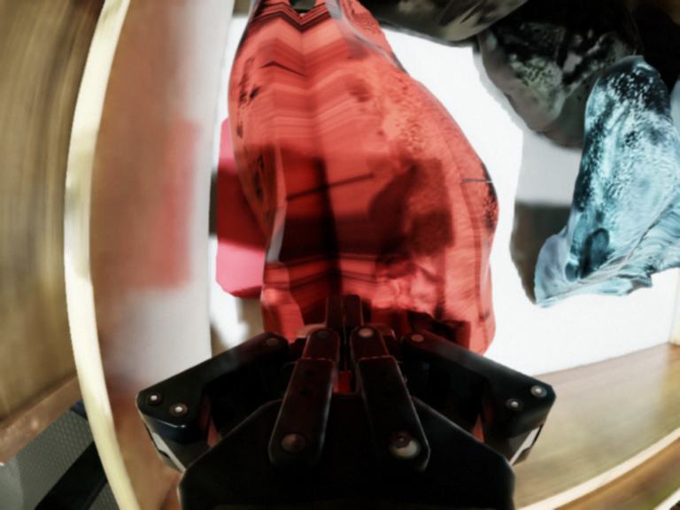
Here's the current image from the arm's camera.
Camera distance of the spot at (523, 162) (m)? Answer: It's 0.254 m away.
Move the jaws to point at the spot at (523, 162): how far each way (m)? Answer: Slide 0.157 m right and 0.075 m up.
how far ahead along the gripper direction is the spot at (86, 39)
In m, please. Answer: Approx. 0.063 m.
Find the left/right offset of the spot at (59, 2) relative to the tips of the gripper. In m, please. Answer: Estimate: 0.195 m left.
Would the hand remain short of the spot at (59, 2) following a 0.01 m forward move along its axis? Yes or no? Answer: Yes
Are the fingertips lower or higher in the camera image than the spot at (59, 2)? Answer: The fingertips are lower in the camera image.
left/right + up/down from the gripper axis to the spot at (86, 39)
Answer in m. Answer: It's 0.200 m left and 0.186 m up in the gripper's frame.
